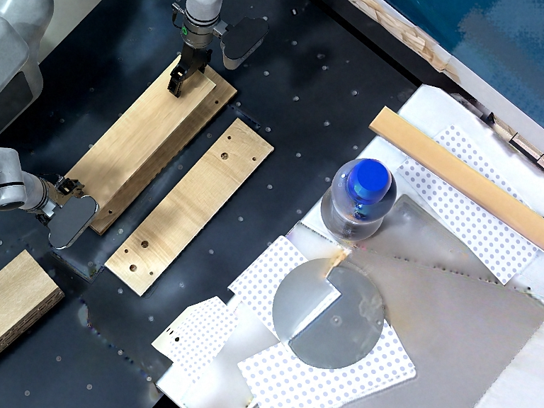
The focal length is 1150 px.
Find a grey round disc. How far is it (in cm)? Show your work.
Pixel: (333, 318)
Edges: (288, 273), (368, 353)
Size in the image = sqrt((368 - 288)^2 + (353 - 273)^2) = 113 px
Actual size: about 19.3 cm
Depth = focal length * actual size / size in the image = 1150 * 19.3 / 113 = 196.4 cm
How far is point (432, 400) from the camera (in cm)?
196.3
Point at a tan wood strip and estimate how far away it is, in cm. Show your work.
Pixel: (498, 200)
Edges: (455, 189), (471, 167)
Size in the image = sqrt((471 - 455)^2 + (189 - 167)^2) = 27 px
Actual size: about 4.9 cm
Depth = focal length * actual size / size in the image = 1150 * 4.9 / 27 = 208.7 cm
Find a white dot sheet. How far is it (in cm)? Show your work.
Pixel: (465, 222)
Edges: (415, 161), (521, 267)
Size in the image = sqrt((521 - 415)^2 + (267 - 161)^2) = 150 px
Actual size: about 25.9 cm
Depth = focal length * actual size / size in the image = 1150 * 25.9 / 150 = 198.6 cm
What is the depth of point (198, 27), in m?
1.896
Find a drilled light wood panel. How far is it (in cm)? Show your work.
Pixel: (241, 161)
Edges: (122, 281), (255, 132)
Size in the image = sqrt((255 - 122)^2 + (281 - 132)^2) = 200 px
Actual size: about 37.5 cm
Depth = focal length * actual size / size in the image = 1150 * 37.5 / 200 = 215.6 cm
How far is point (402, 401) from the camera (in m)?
1.963
